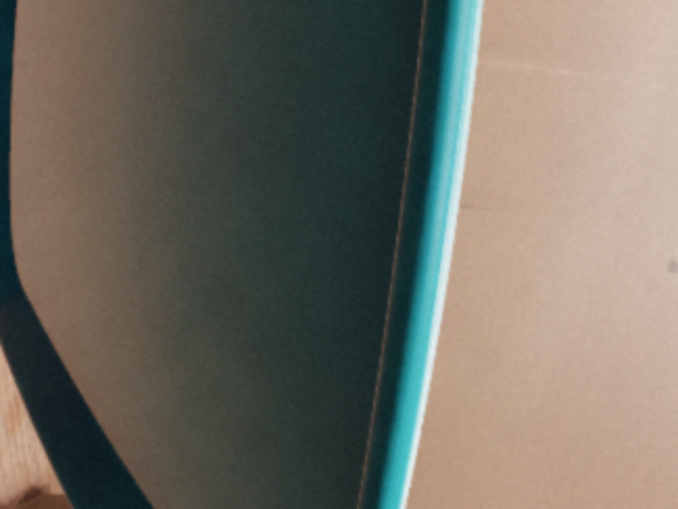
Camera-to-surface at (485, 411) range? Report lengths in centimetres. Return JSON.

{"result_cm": 65.8}

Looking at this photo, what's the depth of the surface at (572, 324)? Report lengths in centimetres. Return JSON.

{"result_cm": 62.9}

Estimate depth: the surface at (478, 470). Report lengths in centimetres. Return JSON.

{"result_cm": 67.7}

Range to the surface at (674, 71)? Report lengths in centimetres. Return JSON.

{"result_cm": 55.9}

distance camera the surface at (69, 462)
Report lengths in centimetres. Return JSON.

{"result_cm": 19.0}

